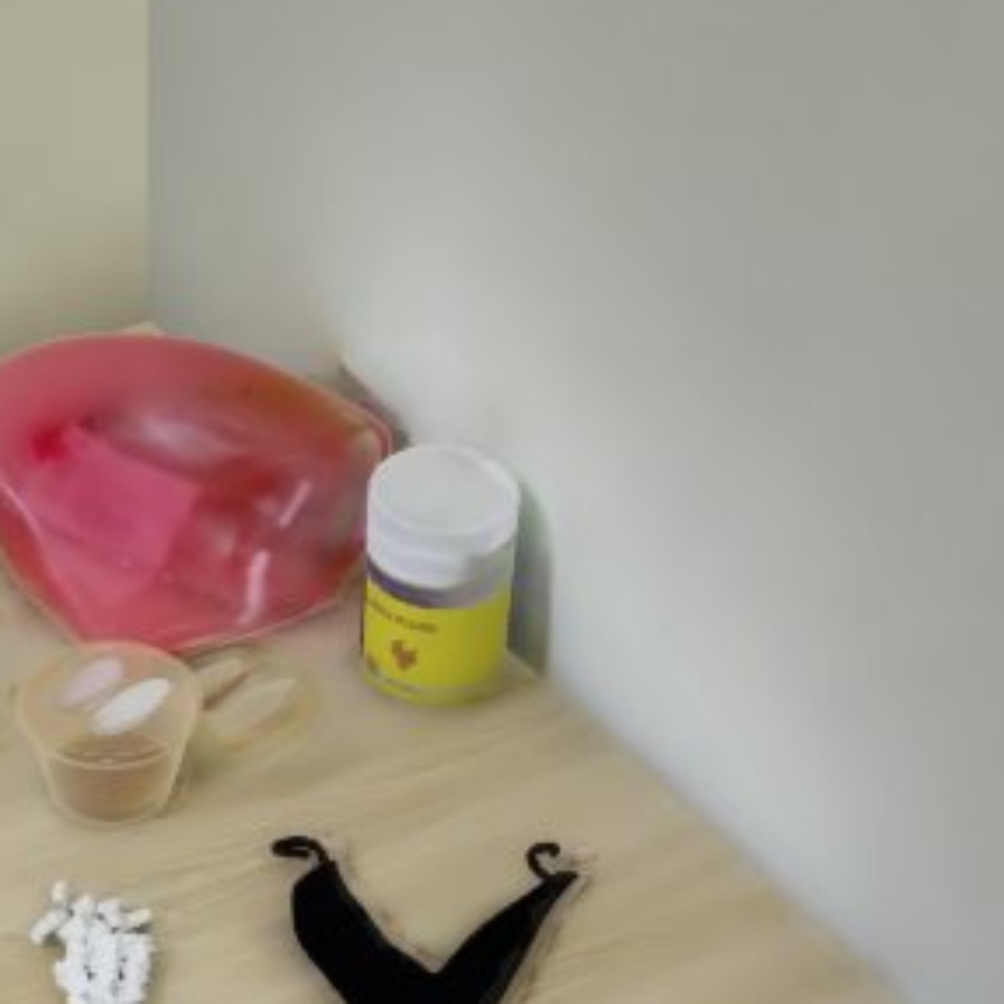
[INFO] object width the plastic cup: 0.07m
[INFO] camera-to-bottle at x=449, y=617 distance: 1.23m
